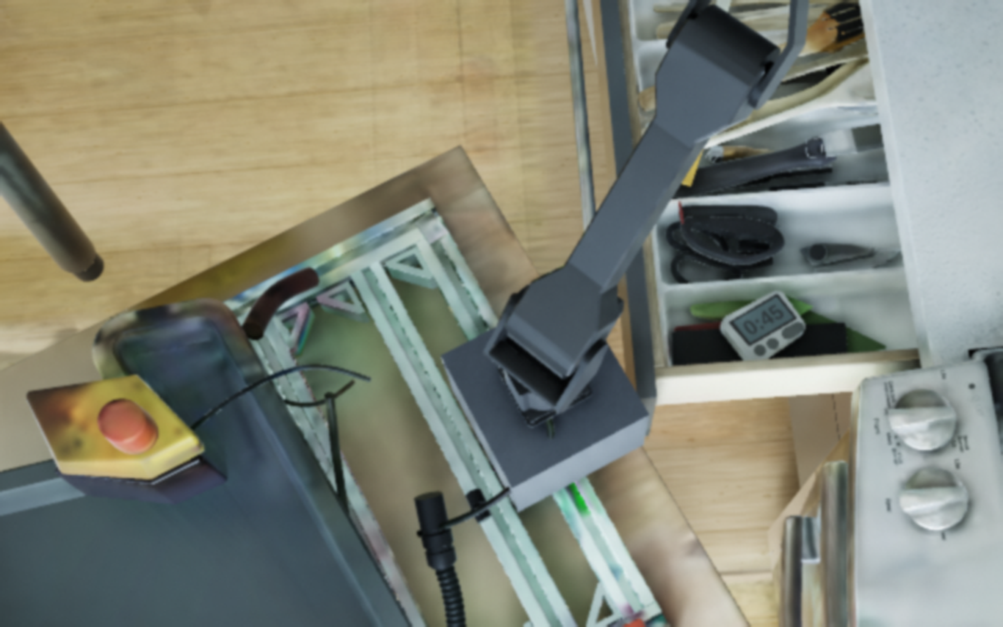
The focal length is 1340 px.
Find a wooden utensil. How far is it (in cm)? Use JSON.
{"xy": [858, 47], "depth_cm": 141.3}
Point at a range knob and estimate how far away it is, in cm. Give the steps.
Position in the image: (926, 431)
Edge pixels: (901, 396), (947, 443)
Apparent size = sqrt((947 - 901)**2 + (443 - 396)**2) = 66 px
True size ~ 5.6 cm
Distance from the camera = focal length * true size / apparent size = 1340 * 5.6 / 66 = 113.7 cm
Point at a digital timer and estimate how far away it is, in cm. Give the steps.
Position in the image: (759, 337)
Edge pixels: (733, 346), (792, 307)
Apparent size = sqrt((792 - 733)**2 + (346 - 307)**2) = 71 px
True size ~ 7.3 cm
Distance from the camera = focal length * true size / apparent size = 1340 * 7.3 / 71 = 137.8 cm
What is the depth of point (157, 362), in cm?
123.4
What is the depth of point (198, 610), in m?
1.161
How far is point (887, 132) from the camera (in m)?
1.289
